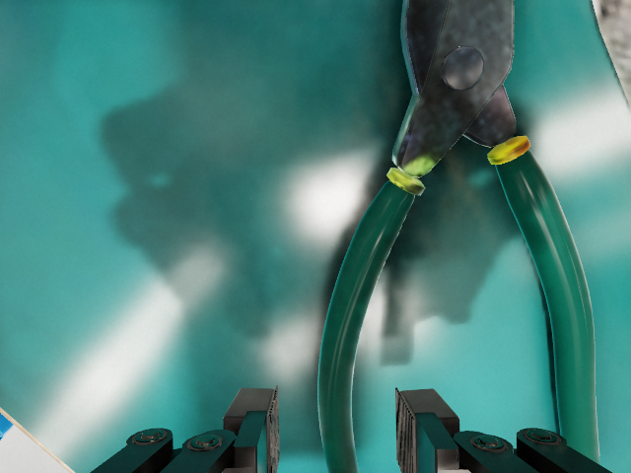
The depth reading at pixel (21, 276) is 108 mm.
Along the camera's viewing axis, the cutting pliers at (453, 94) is 84 mm out.
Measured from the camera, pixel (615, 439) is 128 mm away.
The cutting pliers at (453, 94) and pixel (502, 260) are 46 mm apart.
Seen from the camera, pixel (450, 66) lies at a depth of 80 mm.
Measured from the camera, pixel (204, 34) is 88 mm away.
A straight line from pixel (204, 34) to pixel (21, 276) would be 77 mm long.
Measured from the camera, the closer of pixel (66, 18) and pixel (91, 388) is pixel (66, 18).
